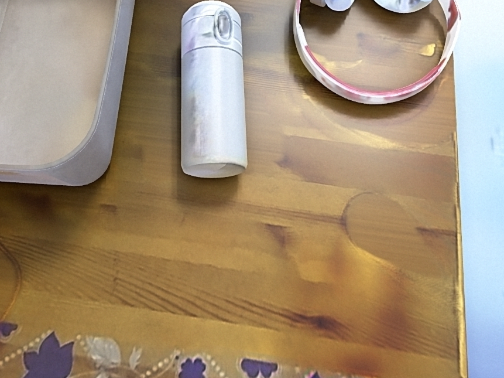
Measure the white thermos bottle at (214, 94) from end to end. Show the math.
Real size ≈ 18.3 cm
Opposite edges: (214, 0), (214, 177)
Size in the image = 177 - 0 = 177 px
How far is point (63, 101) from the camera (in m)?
0.519
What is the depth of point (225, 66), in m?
0.459
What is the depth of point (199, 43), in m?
0.467
